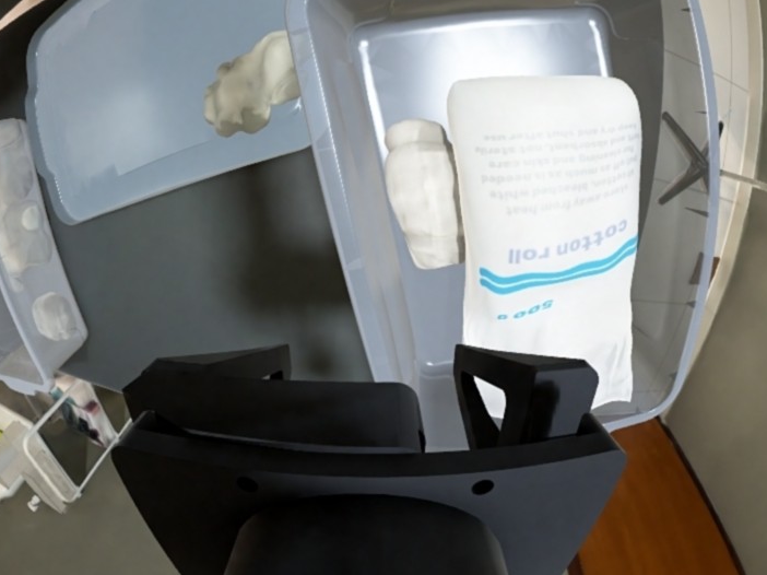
By how much, and which way, is the white cotton pack off to the side of the gripper? Tell me briefly. Answer: It's 0.135m to the right.
Please state the horizontal and vertical adjustment that aligns the gripper's axis with pixel (169, 216). Tell me briefly. Answer: The offset is 0.222m to the left and 0.048m up.
which way to nudge the arm for pixel (189, 272), left or right
Tell me briefly. Answer: Left.
Along the approach axis, how far is the white cotton pack ahead of the jaws? Tell me briefly. Answer: 0.086m forward.
Is pixel (537, 306) sitting left or right of the fingertips? Tell me briefly. Answer: I'm going with right.
remaining fingertip advance to pixel (189, 272)? Tell me briefly. Answer: Pixel (189, 272): 0.217m.
